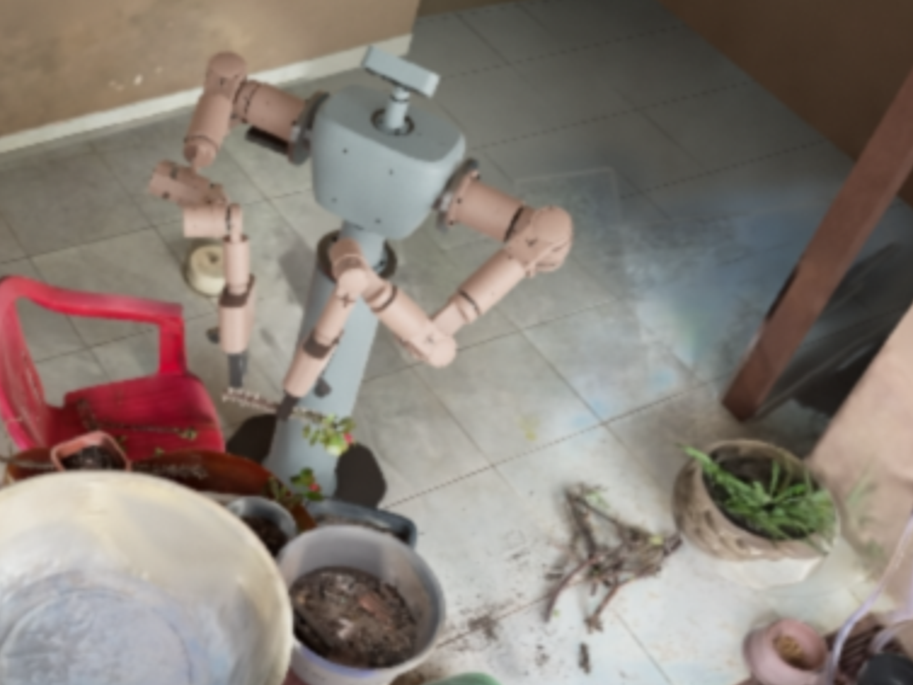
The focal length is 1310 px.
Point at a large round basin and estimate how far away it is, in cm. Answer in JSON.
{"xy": [182, 654], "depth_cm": 221.6}
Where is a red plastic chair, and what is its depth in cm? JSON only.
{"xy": [168, 400], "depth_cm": 316.8}
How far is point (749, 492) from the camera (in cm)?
360.9
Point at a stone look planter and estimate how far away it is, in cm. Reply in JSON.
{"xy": [737, 516], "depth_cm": 354.3}
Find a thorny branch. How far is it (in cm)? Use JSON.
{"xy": [332, 444], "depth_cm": 252.4}
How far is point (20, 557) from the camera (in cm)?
225.2
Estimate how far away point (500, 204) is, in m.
2.67
